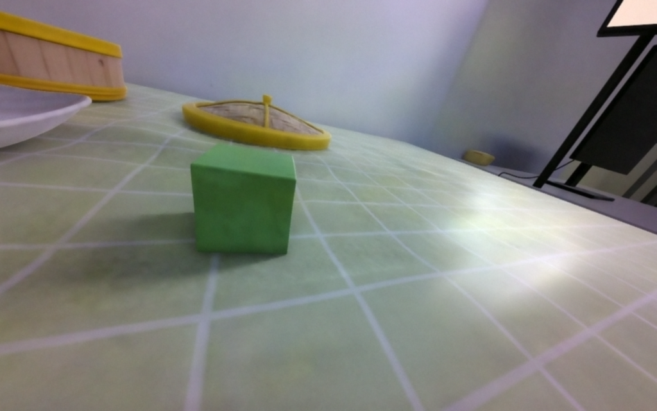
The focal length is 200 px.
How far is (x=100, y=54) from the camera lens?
243 millimetres

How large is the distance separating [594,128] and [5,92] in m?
1.197

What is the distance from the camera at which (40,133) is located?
0.116 metres

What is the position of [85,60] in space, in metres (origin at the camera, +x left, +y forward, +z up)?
(0.274, 0.230, 0.164)

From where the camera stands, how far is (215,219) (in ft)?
0.243

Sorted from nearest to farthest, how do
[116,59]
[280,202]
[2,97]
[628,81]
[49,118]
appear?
1. [280,202]
2. [49,118]
3. [2,97]
4. [116,59]
5. [628,81]

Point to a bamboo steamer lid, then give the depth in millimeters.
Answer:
[271, 121], 272 millimeters

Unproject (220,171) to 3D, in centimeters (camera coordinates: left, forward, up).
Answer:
(3.5, 6.6, 1.1)

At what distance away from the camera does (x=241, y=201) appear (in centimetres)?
7.3

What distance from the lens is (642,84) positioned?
0.607 m

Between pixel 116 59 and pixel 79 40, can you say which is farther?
pixel 116 59

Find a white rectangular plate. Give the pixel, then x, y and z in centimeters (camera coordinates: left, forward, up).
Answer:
(26, 107), at (20.7, 14.0, 6.7)

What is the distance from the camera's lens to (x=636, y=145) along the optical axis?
0.789 metres

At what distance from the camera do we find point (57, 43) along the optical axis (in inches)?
8.10

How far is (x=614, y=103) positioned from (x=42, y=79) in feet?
4.050

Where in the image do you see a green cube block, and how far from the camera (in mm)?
[224,196], 71 mm

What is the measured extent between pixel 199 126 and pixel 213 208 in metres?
0.227

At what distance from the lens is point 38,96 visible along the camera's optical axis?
0.471 feet

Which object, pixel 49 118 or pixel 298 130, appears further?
pixel 298 130

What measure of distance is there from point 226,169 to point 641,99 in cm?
121.9
